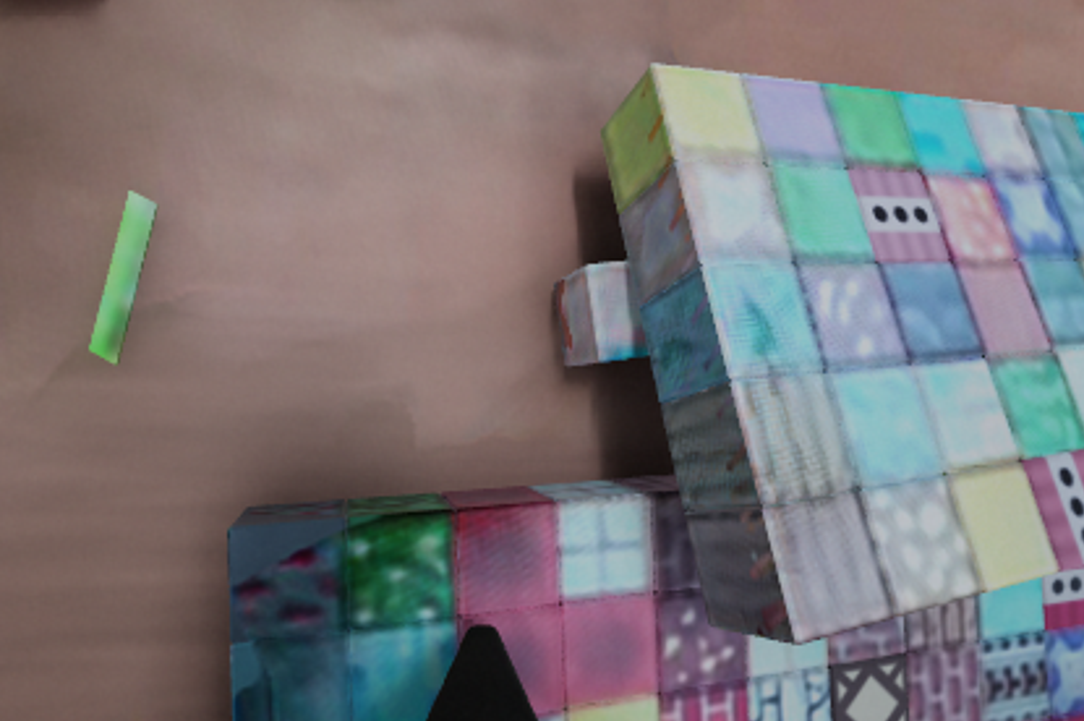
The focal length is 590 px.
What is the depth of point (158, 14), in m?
0.122
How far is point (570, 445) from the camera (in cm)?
13.8
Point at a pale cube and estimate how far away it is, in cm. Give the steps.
Location: (583, 304)
Endpoints: (592, 263), (606, 360)
Size in the image = sqrt((606 - 592)**2 + (360 - 263)**2) = 98 px
Real size ~ 2.0 cm
Distance = focal length * real size / size in the image = 590 * 2.0 / 98 = 12.0 cm
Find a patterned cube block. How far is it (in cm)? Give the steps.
Location: (1053, 374)
Endpoints: (865, 89), (1006, 587)
Size in the image = sqrt((1006 - 865)**2 + (587 - 89)**2) = 518 px
Real size ~ 9.9 cm
Distance = focal length * real size / size in the image = 590 * 9.9 / 518 = 11.3 cm
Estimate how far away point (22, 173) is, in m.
0.115
